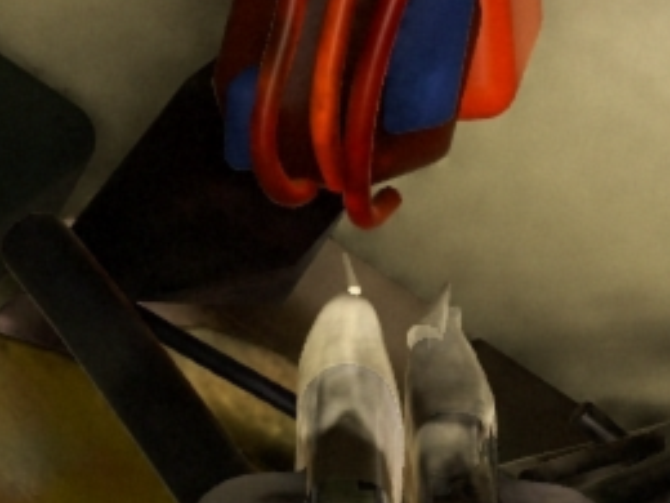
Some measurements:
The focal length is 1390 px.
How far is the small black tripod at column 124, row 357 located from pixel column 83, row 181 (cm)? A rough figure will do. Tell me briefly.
Straight line: 21 cm.
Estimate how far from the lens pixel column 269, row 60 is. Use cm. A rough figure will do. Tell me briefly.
30 cm from the camera.
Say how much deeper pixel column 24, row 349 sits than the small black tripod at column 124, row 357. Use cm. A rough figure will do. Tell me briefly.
Pixel column 24, row 349 is 8 cm farther back.
